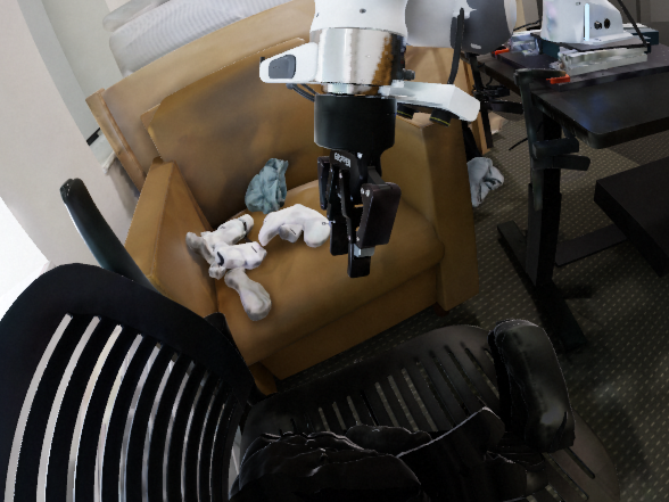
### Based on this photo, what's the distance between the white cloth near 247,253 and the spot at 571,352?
94.4 centimetres

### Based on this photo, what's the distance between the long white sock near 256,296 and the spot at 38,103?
82.0 centimetres

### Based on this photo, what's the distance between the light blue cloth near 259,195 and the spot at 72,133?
64.4 centimetres

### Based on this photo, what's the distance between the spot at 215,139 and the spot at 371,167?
88.7 centimetres

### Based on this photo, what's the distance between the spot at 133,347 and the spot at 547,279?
114.0 centimetres

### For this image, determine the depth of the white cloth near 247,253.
86.6 centimetres

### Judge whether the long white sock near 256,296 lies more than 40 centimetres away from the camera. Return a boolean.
true

